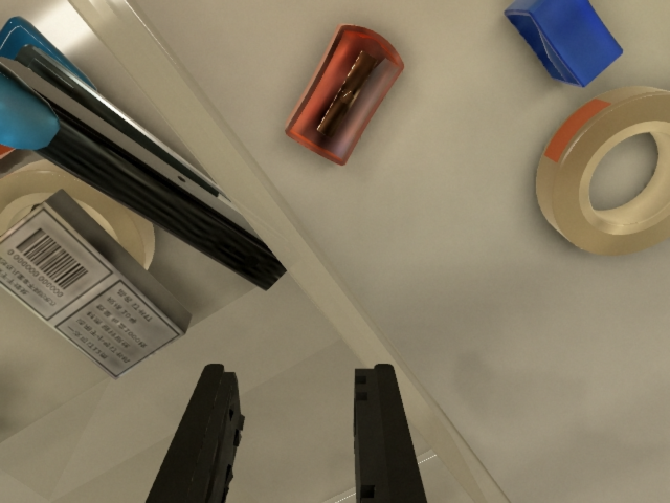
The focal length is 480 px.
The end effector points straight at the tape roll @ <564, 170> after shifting seven centimetres right and two centimetres up.
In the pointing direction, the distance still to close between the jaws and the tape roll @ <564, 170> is six centimetres.
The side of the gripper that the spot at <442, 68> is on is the right.
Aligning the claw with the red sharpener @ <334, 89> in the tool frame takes one centimetre right and five centimetres up.
